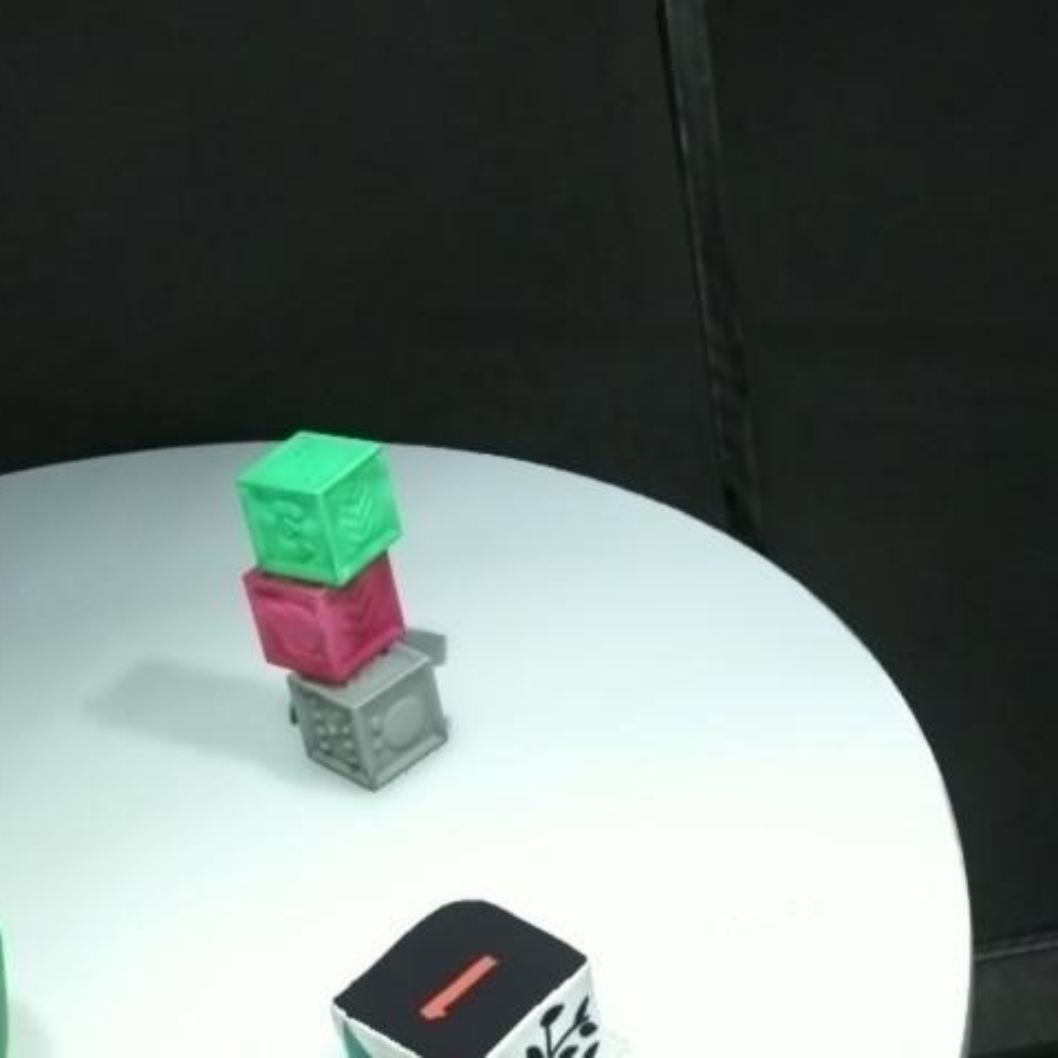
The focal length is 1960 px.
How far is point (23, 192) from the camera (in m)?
1.390
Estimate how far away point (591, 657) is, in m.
1.074
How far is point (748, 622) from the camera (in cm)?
108.1
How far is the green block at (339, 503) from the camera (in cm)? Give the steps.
Actual span ≈ 7.4 cm
Opposite edges: (247, 525), (392, 492)
Apparent span = √((392 − 247)² + (525 − 492)²) = 149 px
Depth = focal length × actual span / apparent span = 1960 × 7.4 / 149 = 97.3 cm
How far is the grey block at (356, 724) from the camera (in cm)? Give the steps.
Actual span ≈ 7.6 cm
Opposite edges: (303, 740), (440, 700)
Apparent span = √((440 − 303)² + (740 − 700)²) = 143 px
Depth = focal length × actual span / apparent span = 1960 × 7.6 / 143 = 104.2 cm
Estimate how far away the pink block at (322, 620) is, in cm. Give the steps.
Actual span ≈ 7.4 cm
Opposite edges: (258, 628), (400, 611)
Apparent span = √((400 − 258)² + (628 − 611)²) = 143 px
Depth = focal length × actual span / apparent span = 1960 × 7.4 / 143 = 101.4 cm
